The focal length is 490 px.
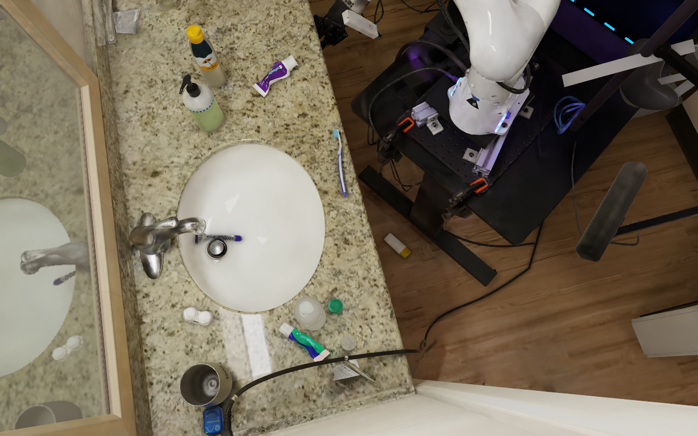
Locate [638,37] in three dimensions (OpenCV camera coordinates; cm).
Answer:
(74.2, -46.1, 125.7)

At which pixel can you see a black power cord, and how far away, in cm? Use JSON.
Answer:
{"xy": [227, 426], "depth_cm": 80.0}

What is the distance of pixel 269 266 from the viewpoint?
1.257 m

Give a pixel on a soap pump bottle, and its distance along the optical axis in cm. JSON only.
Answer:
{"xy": [205, 104], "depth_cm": 111.8}

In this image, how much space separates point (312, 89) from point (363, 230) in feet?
1.305

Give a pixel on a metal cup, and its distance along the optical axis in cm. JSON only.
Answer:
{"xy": [206, 392], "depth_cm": 101.6}

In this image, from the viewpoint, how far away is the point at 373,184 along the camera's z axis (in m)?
2.002

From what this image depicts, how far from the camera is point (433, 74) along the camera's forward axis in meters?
1.400

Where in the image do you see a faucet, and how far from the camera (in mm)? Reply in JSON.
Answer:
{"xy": [142, 236], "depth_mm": 1037}

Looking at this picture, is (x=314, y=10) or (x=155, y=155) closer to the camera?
(x=155, y=155)

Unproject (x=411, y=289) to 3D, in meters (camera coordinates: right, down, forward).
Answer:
(0.246, 0.280, 1.936)

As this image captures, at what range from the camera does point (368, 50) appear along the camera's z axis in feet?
7.466

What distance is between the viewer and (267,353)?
1.059 meters

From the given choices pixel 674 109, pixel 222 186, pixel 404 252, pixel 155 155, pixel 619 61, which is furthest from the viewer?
pixel 674 109

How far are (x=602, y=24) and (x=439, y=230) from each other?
2.834 ft

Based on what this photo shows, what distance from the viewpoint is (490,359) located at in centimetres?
185.0

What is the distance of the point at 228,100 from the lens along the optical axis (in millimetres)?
1250

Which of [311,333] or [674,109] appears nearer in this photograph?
[311,333]

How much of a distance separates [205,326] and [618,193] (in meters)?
0.844

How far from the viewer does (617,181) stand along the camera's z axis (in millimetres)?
765

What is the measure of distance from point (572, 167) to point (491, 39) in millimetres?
554
